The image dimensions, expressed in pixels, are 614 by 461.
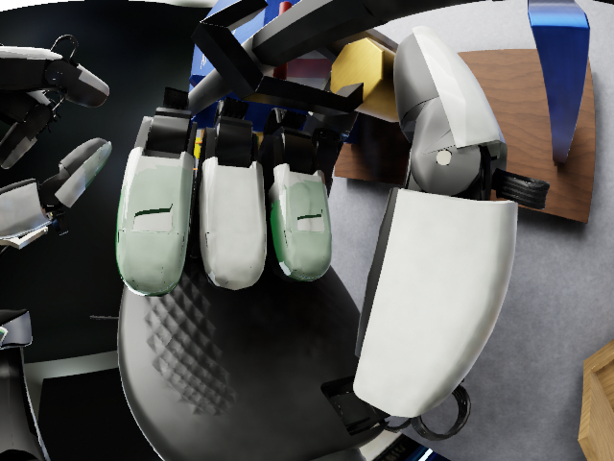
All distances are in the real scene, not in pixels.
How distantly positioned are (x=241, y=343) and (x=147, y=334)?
2.8 cm

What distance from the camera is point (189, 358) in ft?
0.200

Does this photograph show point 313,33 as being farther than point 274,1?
No

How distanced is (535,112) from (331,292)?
13.3 cm

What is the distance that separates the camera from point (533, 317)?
0.358ft

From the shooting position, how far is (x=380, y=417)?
6.3 centimetres

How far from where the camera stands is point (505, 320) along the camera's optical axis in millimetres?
124

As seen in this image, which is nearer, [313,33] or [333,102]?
[313,33]

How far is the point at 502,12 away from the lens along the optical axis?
0.092 metres

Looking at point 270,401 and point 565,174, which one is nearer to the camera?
point 270,401

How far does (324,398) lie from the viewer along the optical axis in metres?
0.065

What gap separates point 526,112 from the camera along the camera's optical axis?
9.4 cm

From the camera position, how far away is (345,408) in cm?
6.8

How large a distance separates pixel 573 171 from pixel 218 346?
16.2cm

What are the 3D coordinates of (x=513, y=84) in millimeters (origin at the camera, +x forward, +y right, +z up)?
(95, 107, 76)

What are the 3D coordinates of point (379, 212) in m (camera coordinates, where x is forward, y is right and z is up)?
(0.197, 0.055, 0.013)

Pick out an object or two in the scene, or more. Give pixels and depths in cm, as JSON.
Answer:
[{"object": "yellow cylinder", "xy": [367, 84], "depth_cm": 7.4}]

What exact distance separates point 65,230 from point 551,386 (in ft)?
1.046
